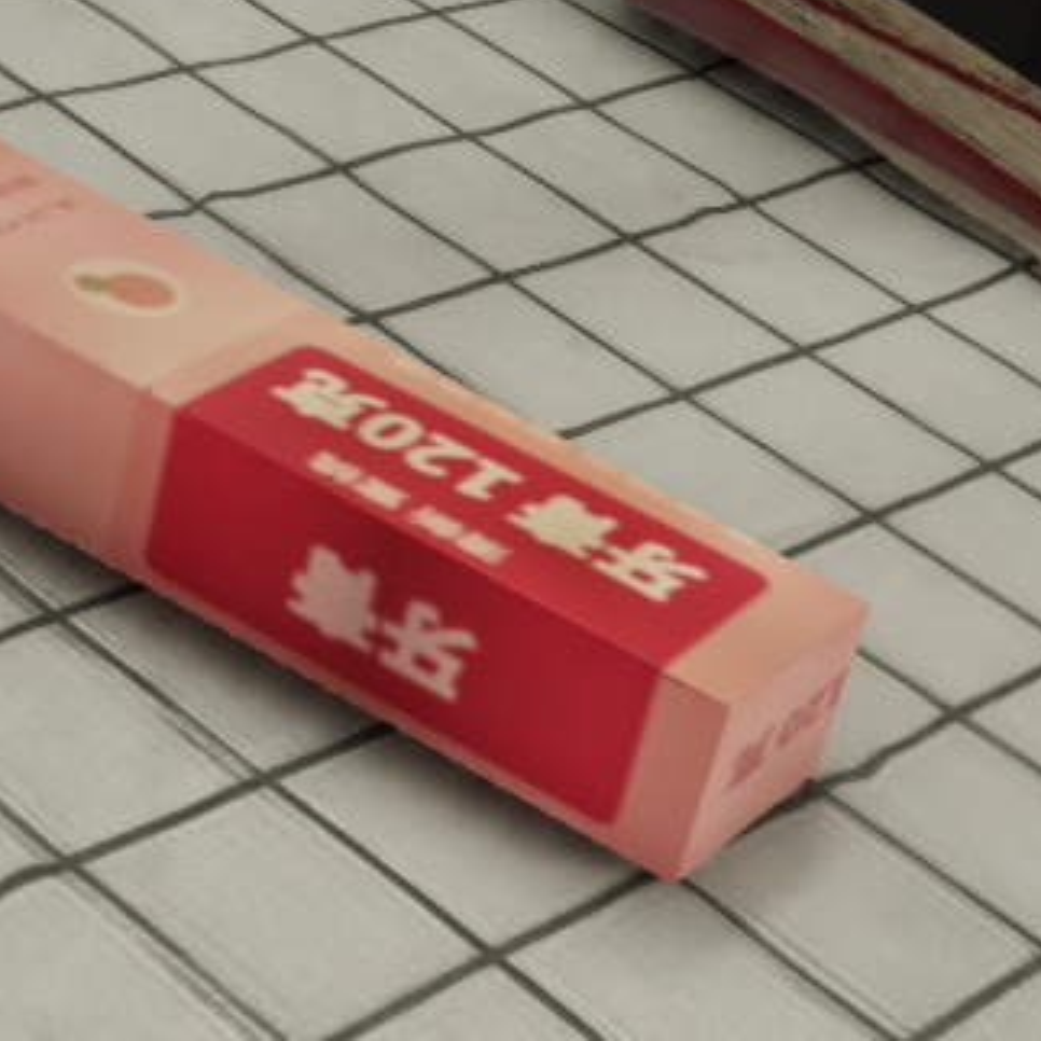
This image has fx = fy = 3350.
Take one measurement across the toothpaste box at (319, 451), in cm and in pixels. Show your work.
Real size ≈ 5.6 cm
Opposite edges: (224, 630), (378, 342)
Size in pixels = √((378 - 224)² + (630 - 342)²) = 327 px
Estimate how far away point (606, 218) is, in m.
0.700
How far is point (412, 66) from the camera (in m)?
0.741
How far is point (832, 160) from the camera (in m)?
0.751
